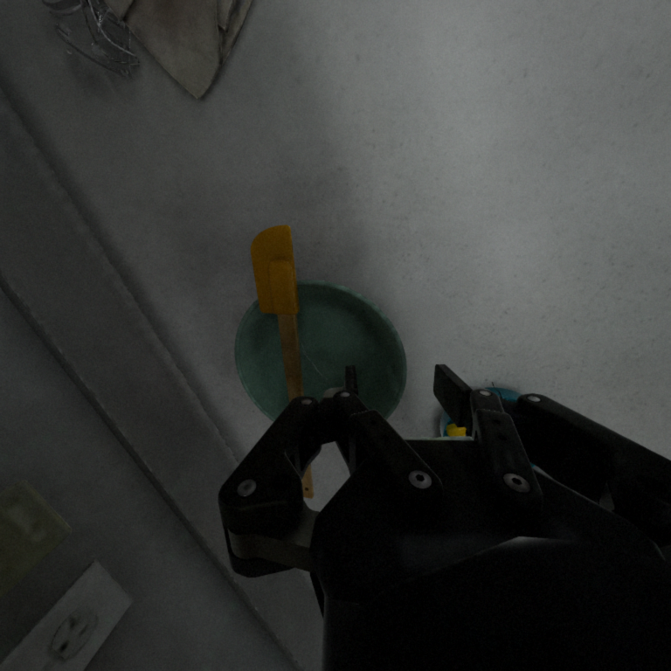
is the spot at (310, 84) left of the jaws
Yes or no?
yes
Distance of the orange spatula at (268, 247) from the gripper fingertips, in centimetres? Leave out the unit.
13.7
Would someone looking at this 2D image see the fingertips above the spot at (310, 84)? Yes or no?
no
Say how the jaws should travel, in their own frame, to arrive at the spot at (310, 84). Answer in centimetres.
left 6.5 / up 23.1 / forward 13.4
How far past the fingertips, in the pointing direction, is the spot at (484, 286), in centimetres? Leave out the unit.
11.4
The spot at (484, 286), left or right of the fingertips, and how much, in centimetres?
right 11.5
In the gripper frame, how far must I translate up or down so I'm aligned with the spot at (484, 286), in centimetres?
up 4.9
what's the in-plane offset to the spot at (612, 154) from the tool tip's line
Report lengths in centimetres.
right 19.0 / up 15.9
